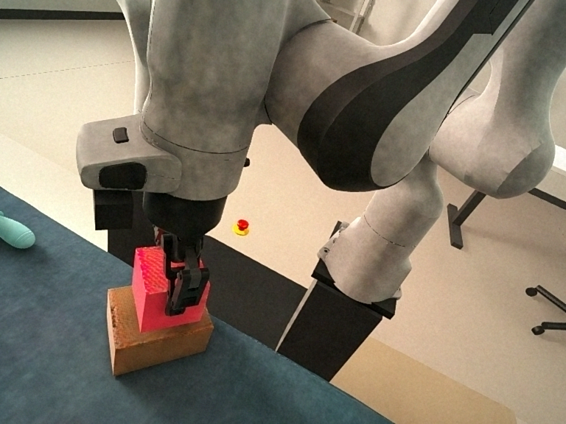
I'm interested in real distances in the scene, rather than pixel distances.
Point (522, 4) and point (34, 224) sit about 66.7 cm from each other.
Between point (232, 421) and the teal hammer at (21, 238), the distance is 39.5 cm.
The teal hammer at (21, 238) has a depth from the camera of 48.4 cm.
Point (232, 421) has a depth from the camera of 41.0 cm.
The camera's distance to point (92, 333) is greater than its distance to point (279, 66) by 19.1 cm.
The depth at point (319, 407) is 45.7 cm.
